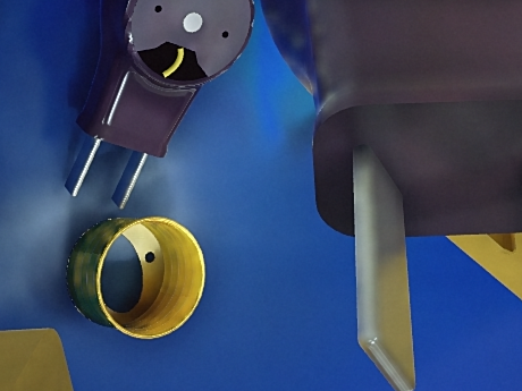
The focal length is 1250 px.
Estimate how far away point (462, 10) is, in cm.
9.7
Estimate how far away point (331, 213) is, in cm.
9.4
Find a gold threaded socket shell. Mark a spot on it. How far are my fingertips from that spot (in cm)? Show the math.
Where the fingertips would meet: pixel (397, 352), depth ≈ 9.7 cm
Gold threaded socket shell: pixel (165, 300), depth ≈ 31.8 cm
Forward = object depth − fingertip depth = 31.8 − 9.7 = 22.1 cm
Right of the fingertips ≈ -5.9 cm
Down from the fingertips ≈ 3.6 cm
Distance = √(forward² + right² + down²) = √(22.1² + (-5.9)² + 3.6²) = 23.2 cm
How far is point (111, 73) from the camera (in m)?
0.297
